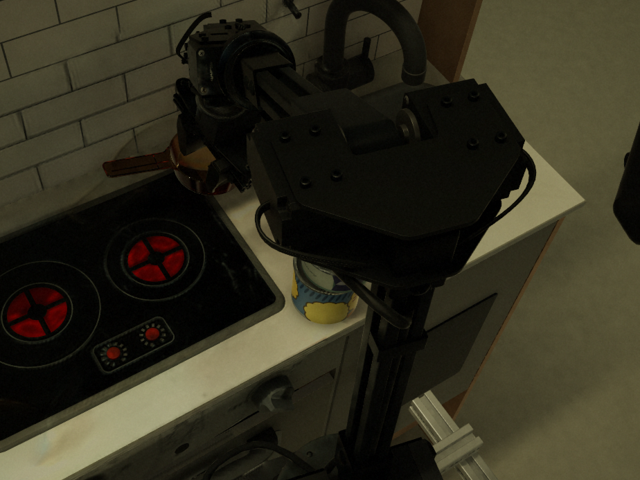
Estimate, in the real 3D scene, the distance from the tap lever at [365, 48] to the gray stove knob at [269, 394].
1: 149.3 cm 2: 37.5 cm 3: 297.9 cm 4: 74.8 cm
2
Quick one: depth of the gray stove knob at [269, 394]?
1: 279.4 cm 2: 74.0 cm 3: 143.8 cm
2
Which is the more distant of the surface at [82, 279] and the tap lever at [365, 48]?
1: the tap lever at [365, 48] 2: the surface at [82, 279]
1
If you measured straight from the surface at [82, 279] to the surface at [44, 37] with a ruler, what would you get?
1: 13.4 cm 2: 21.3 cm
2
